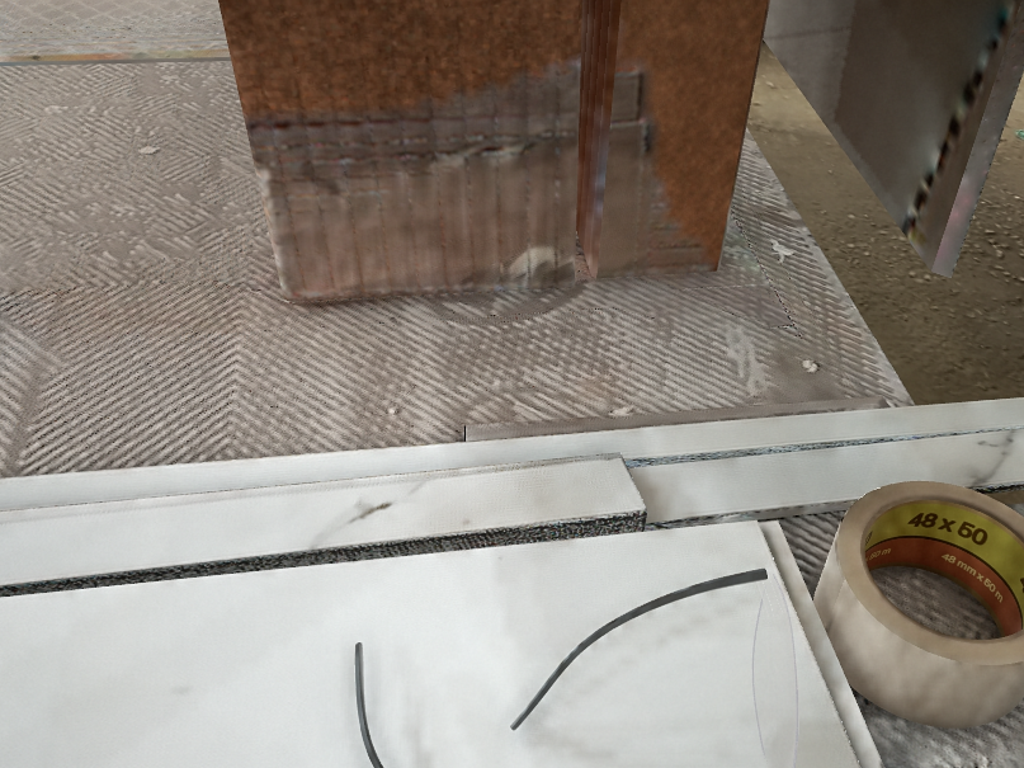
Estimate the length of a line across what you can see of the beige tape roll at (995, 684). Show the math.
True size ~ 11.2 cm
Opposite edges: (887, 710), (993, 498)
Size in pixels = sqrt((993 - 887)**2 + (710 - 498)**2) = 237 px
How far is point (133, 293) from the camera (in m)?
0.66
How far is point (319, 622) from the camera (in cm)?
44.4
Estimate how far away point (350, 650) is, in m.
0.43
